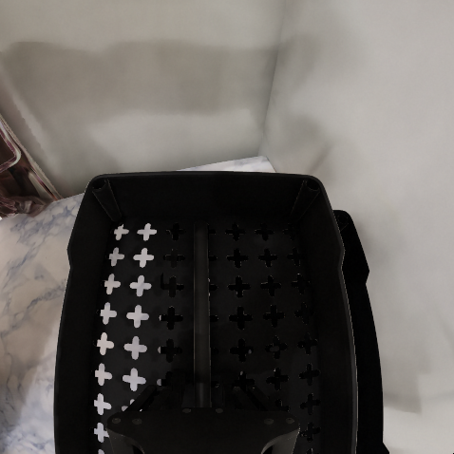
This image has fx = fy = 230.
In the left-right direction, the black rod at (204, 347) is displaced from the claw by 0.2 centimetres right.
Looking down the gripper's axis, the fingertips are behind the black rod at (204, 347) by 1.3 centimetres.
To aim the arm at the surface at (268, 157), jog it 13.6 centimetres right and 28.7 centimetres up.
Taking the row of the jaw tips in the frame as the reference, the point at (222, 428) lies below it.
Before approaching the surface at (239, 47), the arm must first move 5.7 centimetres right and 39.7 centimetres up.
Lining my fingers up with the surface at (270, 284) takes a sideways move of 7.3 centimetres right.
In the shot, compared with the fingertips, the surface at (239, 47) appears higher.
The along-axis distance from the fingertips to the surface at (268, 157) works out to 28.6 centimetres.
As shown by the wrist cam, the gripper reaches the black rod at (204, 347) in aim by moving up.
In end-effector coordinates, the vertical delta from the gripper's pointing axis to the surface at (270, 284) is 5.7 centimetres up.
